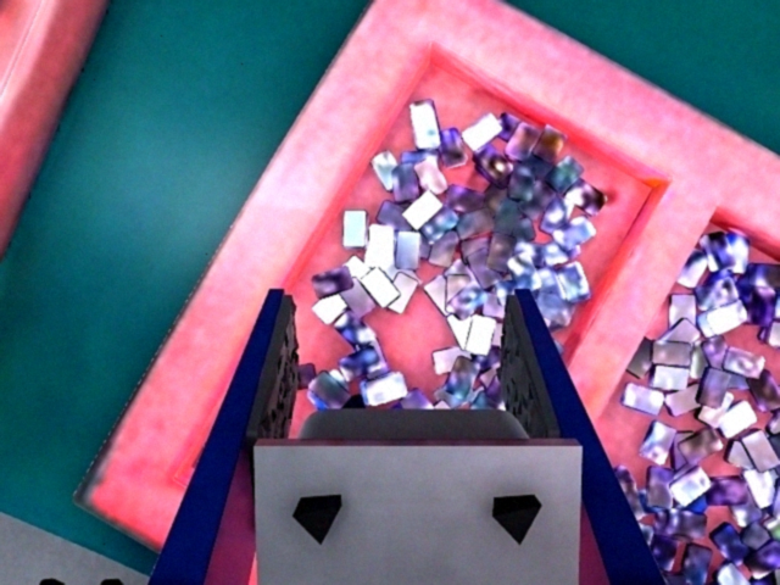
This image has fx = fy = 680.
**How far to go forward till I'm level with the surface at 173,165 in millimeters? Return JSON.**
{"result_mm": 109}

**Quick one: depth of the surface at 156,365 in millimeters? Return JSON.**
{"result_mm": 225}

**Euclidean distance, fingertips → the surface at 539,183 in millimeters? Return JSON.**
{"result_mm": 97}

